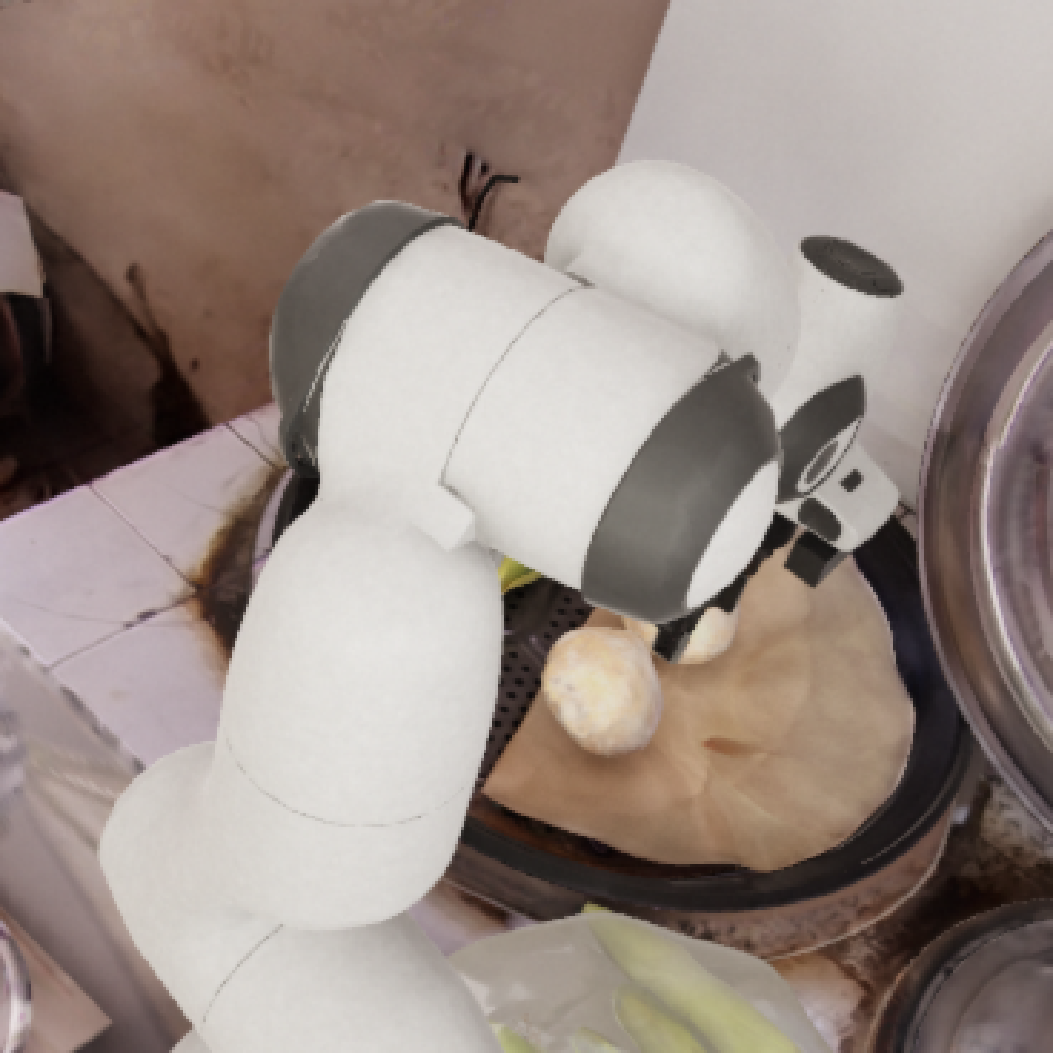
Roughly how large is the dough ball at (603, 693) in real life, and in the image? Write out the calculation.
Actual size ≈ 11.0 cm
Endpoints: (581, 626), (624, 754)
Apparent size = √((624 - 581)² + (754 - 626)²) = 135 px
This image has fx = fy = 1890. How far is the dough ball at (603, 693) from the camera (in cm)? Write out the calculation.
Depth = focal length × actual size / apparent size = 1890 × 11.0 / 135 = 154.0 cm
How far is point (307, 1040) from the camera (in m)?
0.838
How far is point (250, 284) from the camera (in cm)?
251.1
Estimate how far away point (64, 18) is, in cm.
257.4
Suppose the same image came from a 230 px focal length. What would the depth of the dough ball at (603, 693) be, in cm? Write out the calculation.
Depth = focal length × actual size / apparent size = 230 × 11.0 / 135 = 18.7 cm
